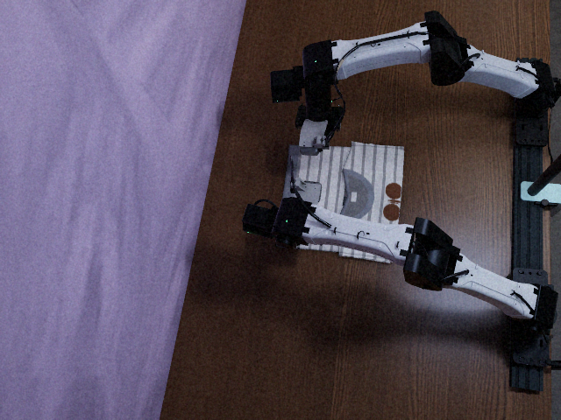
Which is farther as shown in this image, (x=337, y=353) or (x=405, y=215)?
(x=405, y=215)

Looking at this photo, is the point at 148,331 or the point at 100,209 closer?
the point at 100,209

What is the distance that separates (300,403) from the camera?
1.099 metres

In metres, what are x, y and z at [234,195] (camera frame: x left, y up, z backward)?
(0.119, 0.037, -1.279)

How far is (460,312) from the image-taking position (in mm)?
1107

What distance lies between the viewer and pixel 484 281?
876mm

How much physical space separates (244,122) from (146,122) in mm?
437

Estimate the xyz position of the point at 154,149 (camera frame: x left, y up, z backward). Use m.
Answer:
(0.249, 0.120, -0.982)

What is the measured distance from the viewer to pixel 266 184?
1275 millimetres

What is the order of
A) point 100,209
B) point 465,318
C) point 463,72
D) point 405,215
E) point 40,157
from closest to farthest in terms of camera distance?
1. point 40,157
2. point 100,209
3. point 463,72
4. point 465,318
5. point 405,215

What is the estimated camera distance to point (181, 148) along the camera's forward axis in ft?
3.638

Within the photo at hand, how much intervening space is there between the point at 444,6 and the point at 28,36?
111.8 centimetres

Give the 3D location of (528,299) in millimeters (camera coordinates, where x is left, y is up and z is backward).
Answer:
(-453, -164, -909)

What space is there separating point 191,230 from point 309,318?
0.357 meters

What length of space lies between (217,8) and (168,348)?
2.763ft

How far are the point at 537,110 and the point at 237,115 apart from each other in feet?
2.423

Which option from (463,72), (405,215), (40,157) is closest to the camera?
(40,157)

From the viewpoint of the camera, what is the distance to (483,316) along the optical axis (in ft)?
3.601

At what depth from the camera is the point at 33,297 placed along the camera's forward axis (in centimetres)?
67.1

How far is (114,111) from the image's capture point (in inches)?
32.41

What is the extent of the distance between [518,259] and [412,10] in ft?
2.394

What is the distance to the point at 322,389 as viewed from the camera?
3.614 ft

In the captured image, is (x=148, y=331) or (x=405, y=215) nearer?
(x=148, y=331)
